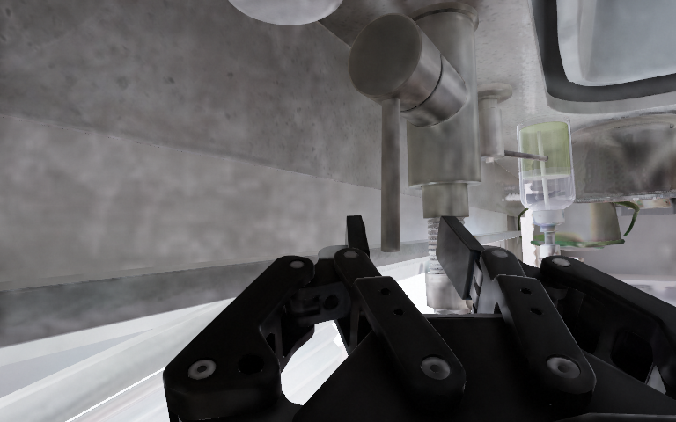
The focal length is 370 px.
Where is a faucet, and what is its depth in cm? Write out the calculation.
Pixel: (451, 130)
Edge pixels: (406, 138), (479, 137)
Span in the image = √((479 - 406)² + (138 - 137)²) = 73 px
Actual span ≈ 4.7 cm
Distance = focal length × actual span / span in the image = 370 × 4.7 / 73 = 23.8 cm
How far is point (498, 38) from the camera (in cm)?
28.3
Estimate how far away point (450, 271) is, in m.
0.154
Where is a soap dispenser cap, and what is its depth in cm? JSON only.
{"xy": [557, 218], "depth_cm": 48.4}
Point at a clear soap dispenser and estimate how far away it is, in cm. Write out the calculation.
Pixel: (553, 177)
Edge pixels: (542, 116), (549, 210)
Span in the image = √((549 - 542)² + (210 - 116)²) = 94 px
Actual span ≈ 12.4 cm
Distance = focal length × actual span / span in the image = 370 × 12.4 / 94 = 48.8 cm
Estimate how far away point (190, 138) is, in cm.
16.6
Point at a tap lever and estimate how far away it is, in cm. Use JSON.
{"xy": [393, 77], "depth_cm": 18.2}
